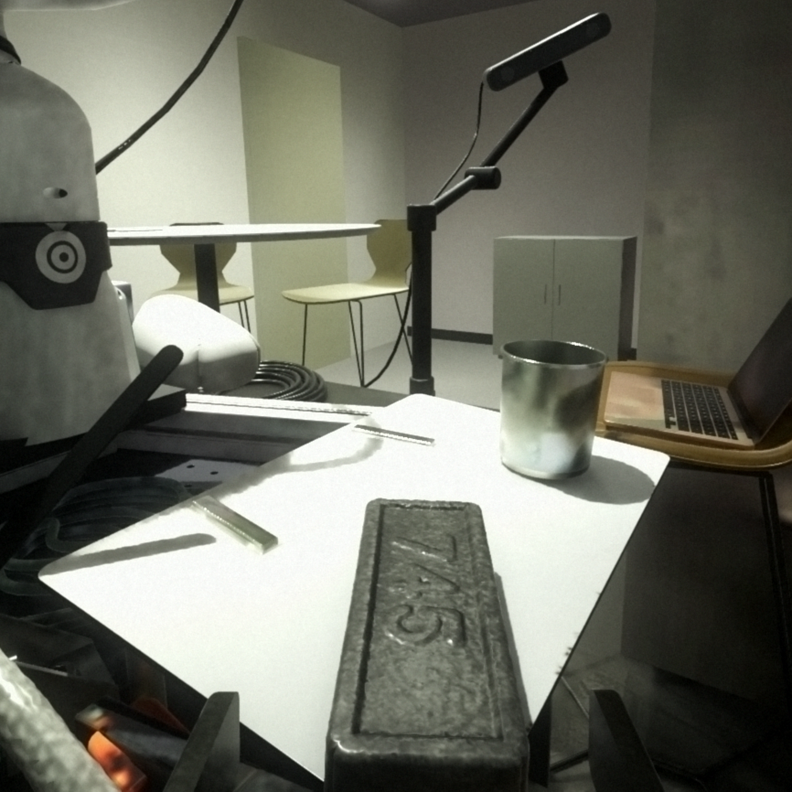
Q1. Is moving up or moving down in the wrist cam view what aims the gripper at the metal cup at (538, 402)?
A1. Up.

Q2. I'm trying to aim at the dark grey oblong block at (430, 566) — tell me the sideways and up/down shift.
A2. Right 0.5 centimetres, up 0.4 centimetres.

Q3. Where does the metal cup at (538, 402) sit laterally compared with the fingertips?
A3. Right 6.8 centimetres.

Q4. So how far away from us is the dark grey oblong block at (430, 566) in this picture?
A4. 21.4 centimetres.

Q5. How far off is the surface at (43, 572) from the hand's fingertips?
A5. 17.8 centimetres.

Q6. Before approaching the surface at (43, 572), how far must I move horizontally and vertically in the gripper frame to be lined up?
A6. Left 15.4 centimetres, down 1.3 centimetres.

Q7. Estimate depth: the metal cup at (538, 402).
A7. 33.4 centimetres.

